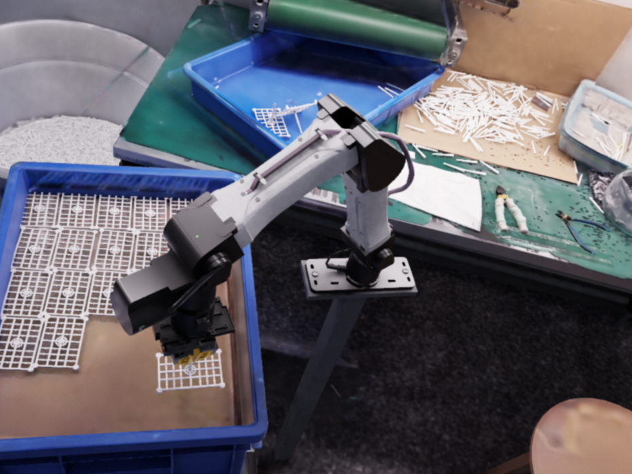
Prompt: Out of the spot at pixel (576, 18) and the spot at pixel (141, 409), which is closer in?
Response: spot at pixel (141, 409)

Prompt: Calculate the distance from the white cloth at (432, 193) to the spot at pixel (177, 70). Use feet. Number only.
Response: 2.1

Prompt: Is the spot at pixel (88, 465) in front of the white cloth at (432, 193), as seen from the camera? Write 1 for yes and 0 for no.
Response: 1

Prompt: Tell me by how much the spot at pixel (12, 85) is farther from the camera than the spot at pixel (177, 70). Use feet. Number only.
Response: 1.2

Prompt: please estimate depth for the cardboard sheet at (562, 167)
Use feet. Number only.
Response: 5.0

